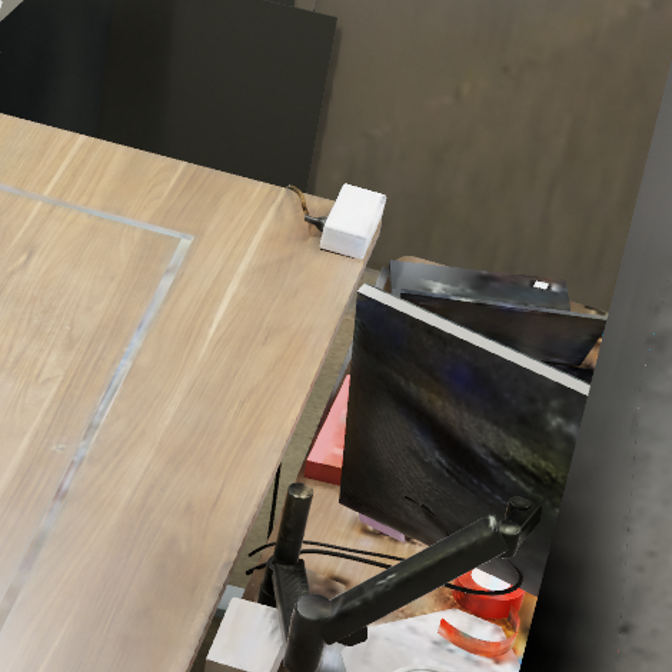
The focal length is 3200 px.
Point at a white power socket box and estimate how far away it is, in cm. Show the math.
Position in the image: (359, 215)
Edges: (330, 213), (375, 231)
Size in the image = sqrt((375 - 330)**2 + (231 - 213)**2) = 48 px
Actual size ~ 7.7 cm
Distance = focal length * actual size / size in the image = 3200 * 7.7 / 48 = 513.3 cm
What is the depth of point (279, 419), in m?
4.660
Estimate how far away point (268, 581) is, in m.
4.384
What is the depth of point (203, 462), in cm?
455.2
